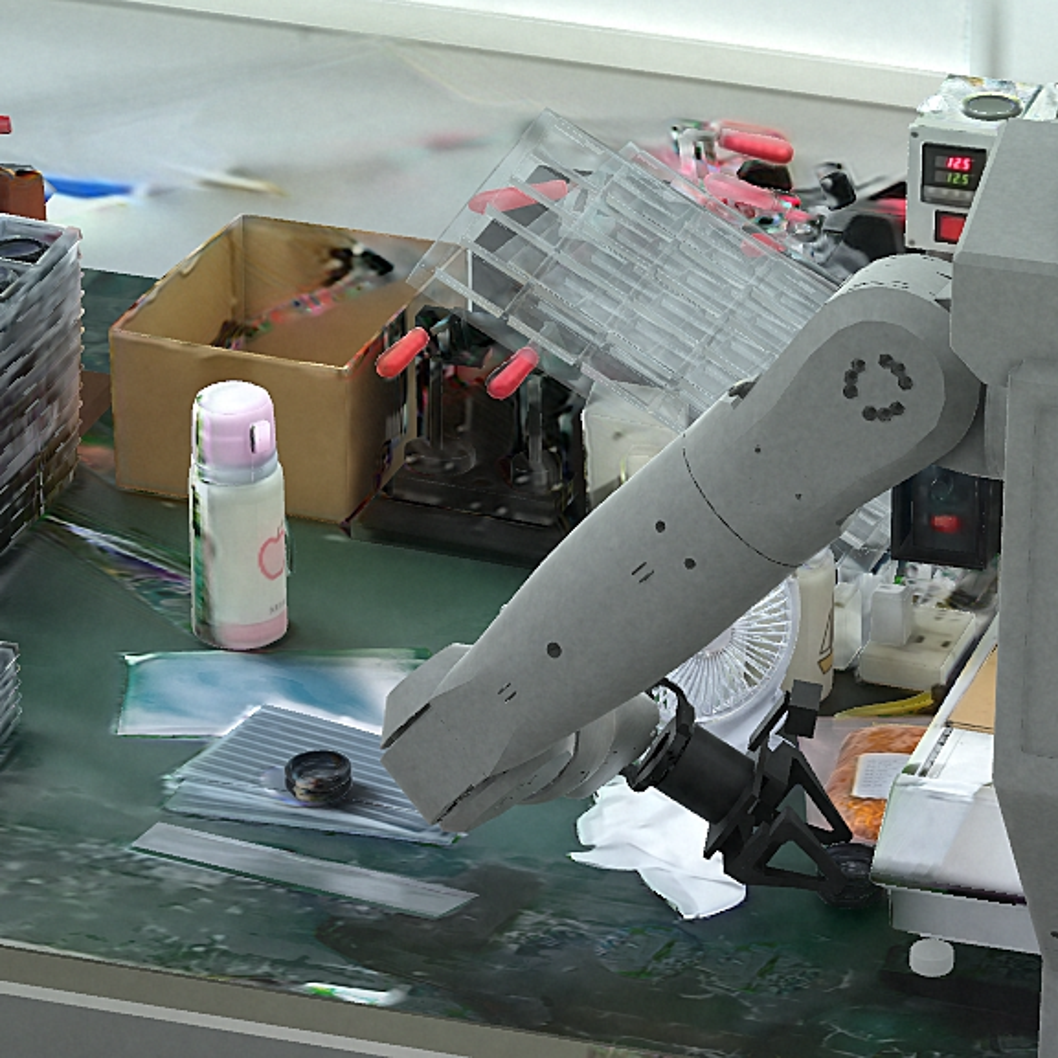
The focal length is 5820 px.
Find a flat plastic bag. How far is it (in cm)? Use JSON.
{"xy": [188, 693], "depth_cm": 459.9}
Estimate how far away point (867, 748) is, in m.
4.508
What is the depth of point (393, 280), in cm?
508.9
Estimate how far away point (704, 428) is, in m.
3.667
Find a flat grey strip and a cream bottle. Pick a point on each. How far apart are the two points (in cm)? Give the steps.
Flat grey strip: pixel (313, 875), depth ≈ 433.9 cm
Cream bottle: pixel (245, 509), depth ≈ 461.7 cm
Difference in the image plane ≈ 28.6 cm
Depth difference = 461.7 − 433.9 = 27.8 cm
Distance = √(difference in the image plane² + depth difference²) = √(28.6² + 27.8²) = 39.9 cm
